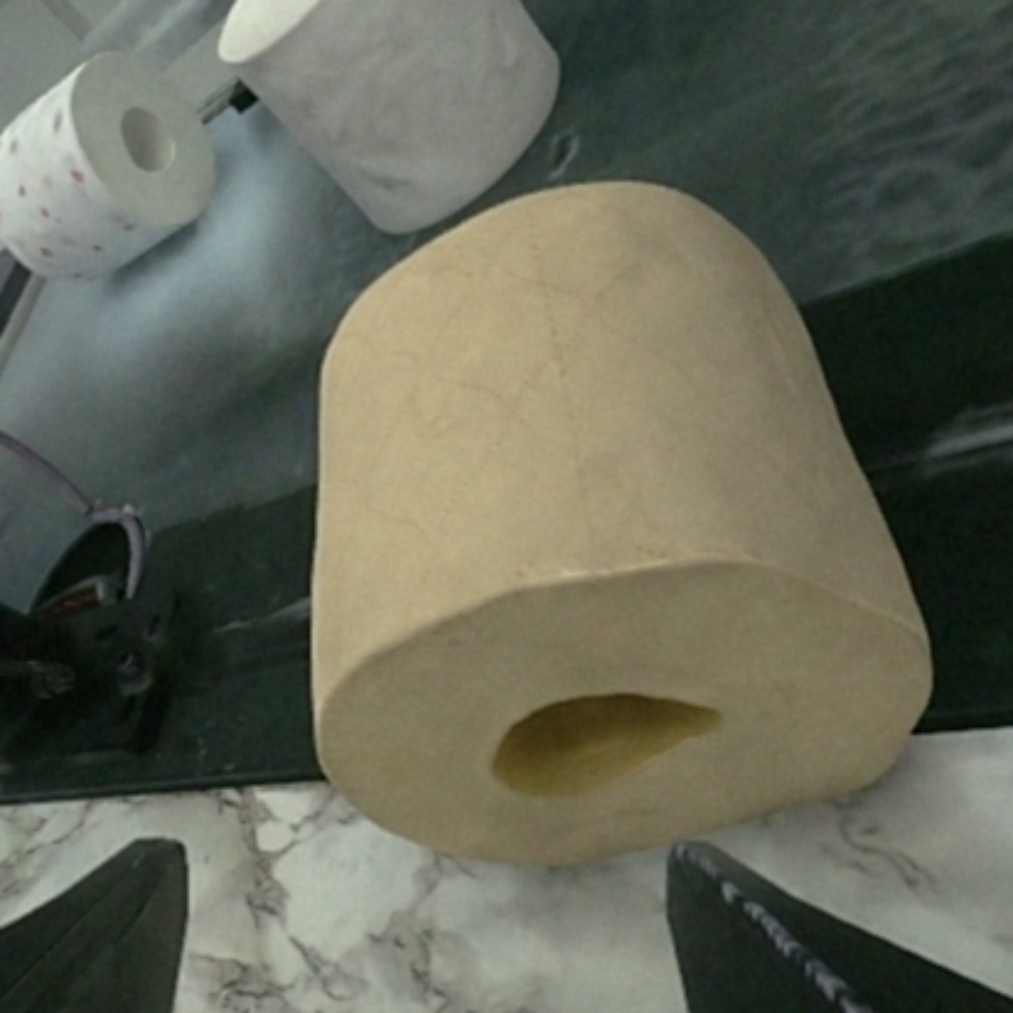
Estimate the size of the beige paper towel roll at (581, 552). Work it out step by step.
Actual span ~ 14.4 cm
Edges: (484, 212), (665, 845)
Span in pixels = sqrt((665 - 484)**2 + (845 - 212)**2) = 658 px
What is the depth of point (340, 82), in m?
0.37
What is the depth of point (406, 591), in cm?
15.5
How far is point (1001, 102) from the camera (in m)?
0.26
